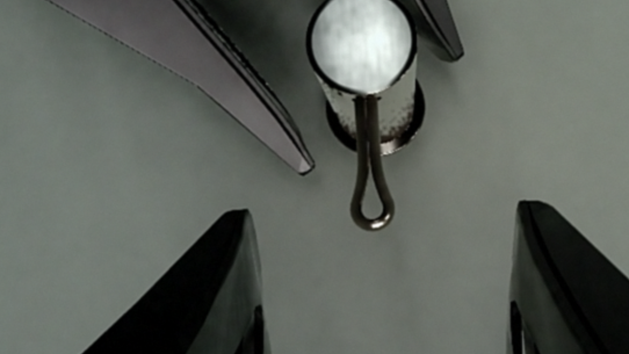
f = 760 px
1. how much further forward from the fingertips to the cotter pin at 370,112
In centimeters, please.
4.0 cm.
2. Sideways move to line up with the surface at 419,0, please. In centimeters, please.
Right: 1.0 cm.
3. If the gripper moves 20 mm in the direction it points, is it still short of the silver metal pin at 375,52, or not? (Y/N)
Y.
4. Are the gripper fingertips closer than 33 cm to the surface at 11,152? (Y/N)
Y.
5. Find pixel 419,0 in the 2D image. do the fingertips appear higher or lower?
Lower.
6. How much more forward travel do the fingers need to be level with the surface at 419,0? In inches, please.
3.1 in.
